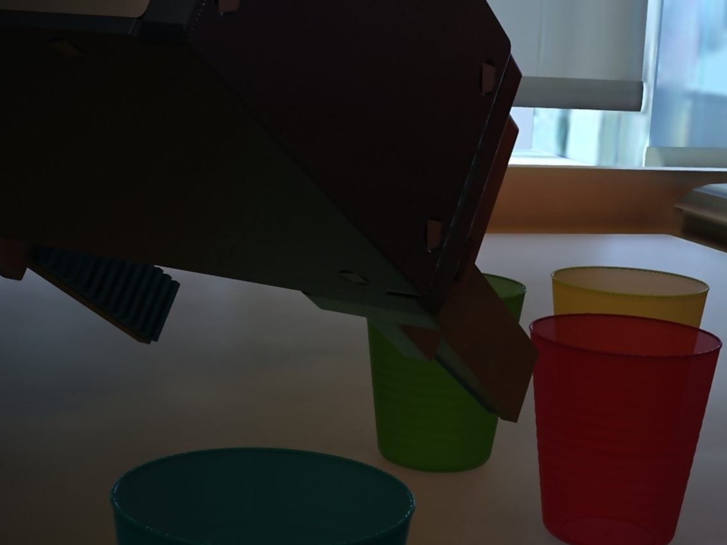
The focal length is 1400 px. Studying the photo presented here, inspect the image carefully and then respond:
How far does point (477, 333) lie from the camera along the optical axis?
27.4 cm

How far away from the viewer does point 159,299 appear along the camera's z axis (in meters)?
0.35

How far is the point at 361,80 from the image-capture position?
0.17 meters

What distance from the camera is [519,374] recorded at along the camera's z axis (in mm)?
297

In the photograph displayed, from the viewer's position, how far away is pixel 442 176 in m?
0.20

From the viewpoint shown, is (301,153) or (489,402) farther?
(489,402)

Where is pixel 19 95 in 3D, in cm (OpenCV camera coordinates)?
(-4.3, -2.2, 17.6)

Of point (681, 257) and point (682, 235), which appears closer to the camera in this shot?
point (681, 257)

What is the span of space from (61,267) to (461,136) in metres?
0.14

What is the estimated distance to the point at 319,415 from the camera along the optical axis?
71.4 centimetres

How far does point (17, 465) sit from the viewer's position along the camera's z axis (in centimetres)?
61.3

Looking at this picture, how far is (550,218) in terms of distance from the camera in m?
1.40

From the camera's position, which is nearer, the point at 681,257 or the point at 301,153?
the point at 301,153

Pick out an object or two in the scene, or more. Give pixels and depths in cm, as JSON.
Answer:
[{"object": "red plastic cup", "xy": [629, 372], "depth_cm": 51.7}]

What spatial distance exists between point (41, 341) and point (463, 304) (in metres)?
0.61

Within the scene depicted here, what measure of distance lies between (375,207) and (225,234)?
1.13 inches

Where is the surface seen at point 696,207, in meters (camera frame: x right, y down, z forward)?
(0.332, -0.065, 1.399)

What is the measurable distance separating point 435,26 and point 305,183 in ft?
0.11
